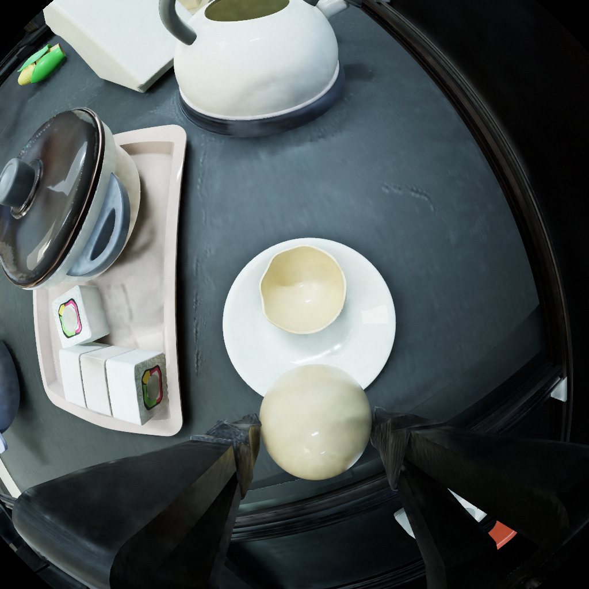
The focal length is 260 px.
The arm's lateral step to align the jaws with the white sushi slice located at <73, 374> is fifteen centimetres left.
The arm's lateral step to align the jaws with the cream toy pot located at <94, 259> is eleven centimetres left.
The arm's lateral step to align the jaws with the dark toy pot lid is thirteen centimetres left.
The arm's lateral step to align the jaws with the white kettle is three centimetres left.
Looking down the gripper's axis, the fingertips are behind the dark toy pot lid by one centimetre.
